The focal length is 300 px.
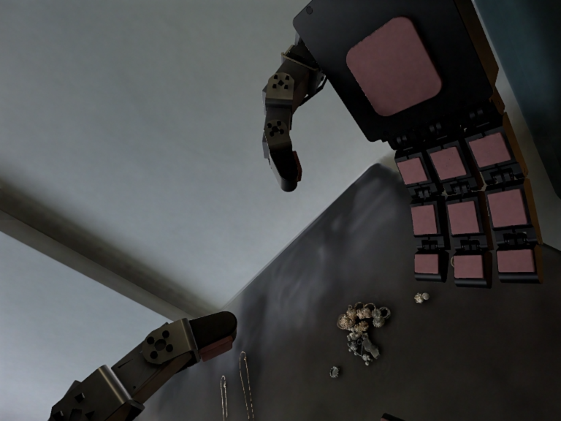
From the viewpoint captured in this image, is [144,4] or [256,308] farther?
[256,308]

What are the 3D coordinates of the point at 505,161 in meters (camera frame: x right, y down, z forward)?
(0.185, -0.041, 0.246)

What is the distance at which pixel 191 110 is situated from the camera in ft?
1.79

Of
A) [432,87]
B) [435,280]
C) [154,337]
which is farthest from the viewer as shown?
[435,280]

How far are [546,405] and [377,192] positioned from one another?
1.244ft

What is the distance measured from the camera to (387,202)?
1.744 ft

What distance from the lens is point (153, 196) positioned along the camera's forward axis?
23.73 inches

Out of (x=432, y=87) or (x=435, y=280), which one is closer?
(x=432, y=87)

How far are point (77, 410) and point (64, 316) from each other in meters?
0.62

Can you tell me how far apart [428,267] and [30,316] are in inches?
29.97

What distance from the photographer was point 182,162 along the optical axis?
584 mm

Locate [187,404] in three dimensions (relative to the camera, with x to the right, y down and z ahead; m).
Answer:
(-0.182, 0.379, 0.582)

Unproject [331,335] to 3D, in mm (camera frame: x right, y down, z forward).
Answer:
(75, 184, 441)

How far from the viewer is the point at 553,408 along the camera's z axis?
0.24 m

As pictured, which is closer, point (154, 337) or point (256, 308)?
point (154, 337)

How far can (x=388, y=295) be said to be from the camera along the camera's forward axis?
1.356 ft

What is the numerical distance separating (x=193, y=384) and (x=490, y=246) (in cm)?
59.2

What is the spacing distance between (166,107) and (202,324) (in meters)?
0.46

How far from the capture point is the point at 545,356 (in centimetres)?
26.3

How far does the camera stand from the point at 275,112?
254 millimetres

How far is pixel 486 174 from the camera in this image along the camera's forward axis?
0.872 feet

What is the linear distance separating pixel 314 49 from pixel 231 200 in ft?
1.38

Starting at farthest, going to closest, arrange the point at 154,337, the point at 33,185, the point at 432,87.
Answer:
1. the point at 33,185
2. the point at 432,87
3. the point at 154,337
